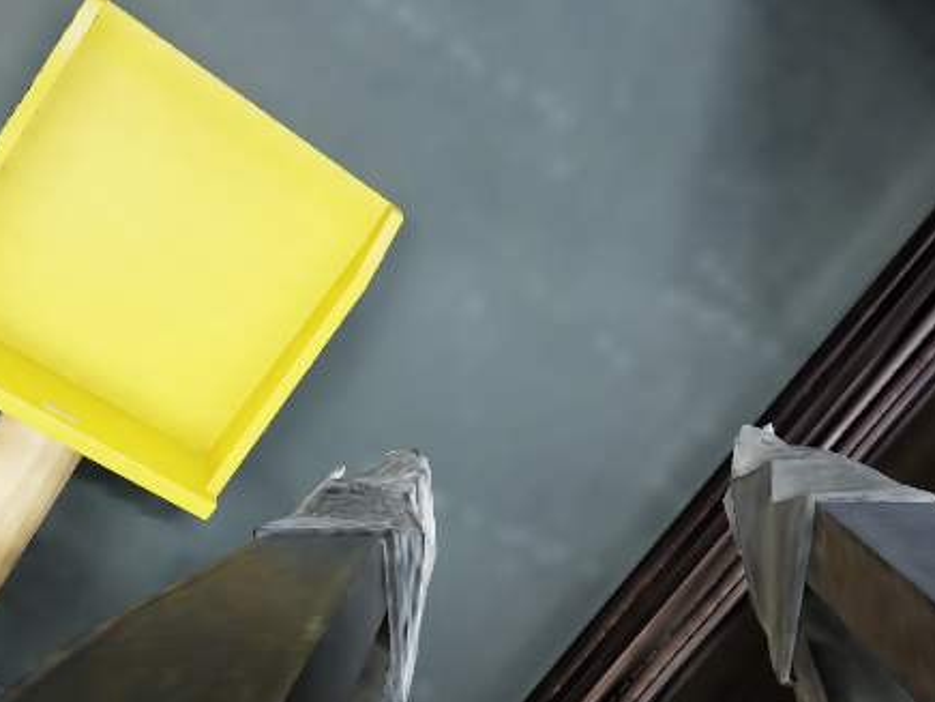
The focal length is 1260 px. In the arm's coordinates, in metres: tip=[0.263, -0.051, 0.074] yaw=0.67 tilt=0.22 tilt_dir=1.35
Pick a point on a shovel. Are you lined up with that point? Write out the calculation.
Shovel: pixel (112, 194)
Going straight down, the gripper lands at: (431, 190)
Offset right in the image ≈ -0.061 m
Offset up in the image ≈ 0.005 m
Image right, in the arm's axes = (cos(yaw), sin(yaw)) = (cos(0.67), sin(0.67)) = (0.784, 0.621)
Image up, in the arm's axes = (-sin(yaw), cos(yaw)) = (-0.621, 0.784)
Move = offset right * image right + offset up * image up = -0.061 * (0.784, 0.621) + 0.005 * (-0.621, 0.784) = (-0.051, -0.034) m
New position = tip + move = (0.263, -0.051) + (-0.051, -0.034) = (0.212, -0.085) m
Length of the move = sqrt((-0.051)^2 + (-0.034)^2) = 0.061 m
Lined up (within 0.02 m)? 0.061 >= 0.02, so no
